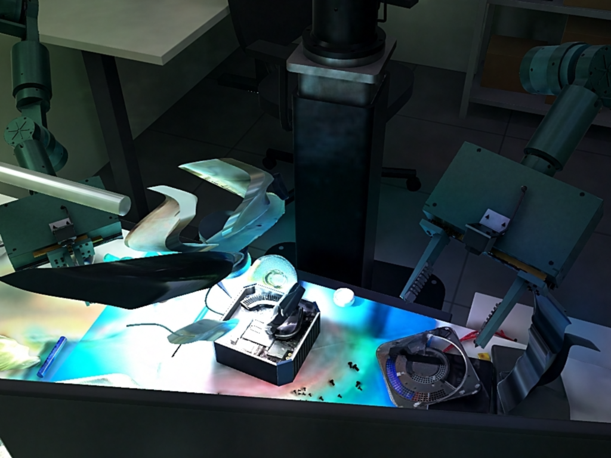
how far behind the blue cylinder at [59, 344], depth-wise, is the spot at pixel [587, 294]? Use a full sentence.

From the viewpoint, the spot at pixel [587, 294] is farther than the blue cylinder at [59, 344] by approximately 1133 mm.

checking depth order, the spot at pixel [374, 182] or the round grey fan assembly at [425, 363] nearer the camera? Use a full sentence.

Of the round grey fan assembly at [425, 363] and the spot at pixel [374, 182], the one nearer the lens is the round grey fan assembly at [425, 363].

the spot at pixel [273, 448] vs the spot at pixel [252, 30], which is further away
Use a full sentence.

Of the spot at pixel [273, 448] and the spot at pixel [252, 30], the one with the larger depth is the spot at pixel [252, 30].

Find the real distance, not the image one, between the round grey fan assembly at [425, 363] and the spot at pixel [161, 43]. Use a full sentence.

The estimated distance from the spot at pixel [161, 43] to the round grey fan assembly at [425, 363] is 1231 mm.

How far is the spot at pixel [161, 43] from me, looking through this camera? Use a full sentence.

The distance from the camera to the spot at pixel [161, 43] is 1691 mm.

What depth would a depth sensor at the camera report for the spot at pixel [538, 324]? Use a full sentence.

The distance between the lens and the spot at pixel [538, 324] is 719 mm.

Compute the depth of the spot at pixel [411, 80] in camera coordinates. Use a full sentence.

From where the picture was taken, the spot at pixel [411, 80] is about 2112 mm away.

